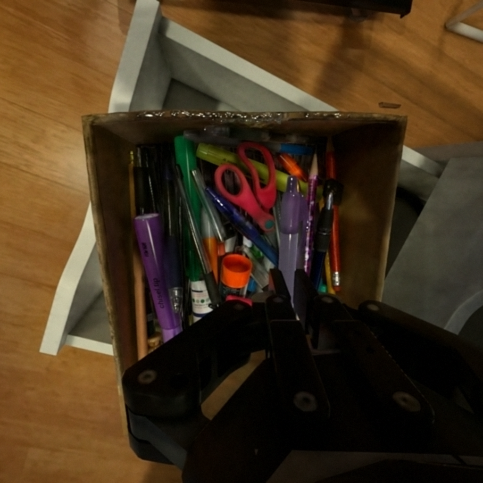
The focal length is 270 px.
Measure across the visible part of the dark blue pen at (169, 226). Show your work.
True size ≈ 13.8 cm
Edges: (163, 141), (176, 313)
Apparent size = √((176 - 163)² + (313 - 141)²) = 172 px
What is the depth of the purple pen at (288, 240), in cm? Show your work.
True size ≈ 1.5 cm
Edges: (280, 240), (305, 242)
Apparent size = √((305 - 280)² + (242 - 240)²) = 25 px
Distance = focal length × true size / apparent size = 270 × 1.5 / 25 = 16.2 cm
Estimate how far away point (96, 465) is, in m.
0.894
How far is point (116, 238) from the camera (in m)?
0.199
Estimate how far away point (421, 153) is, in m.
0.312
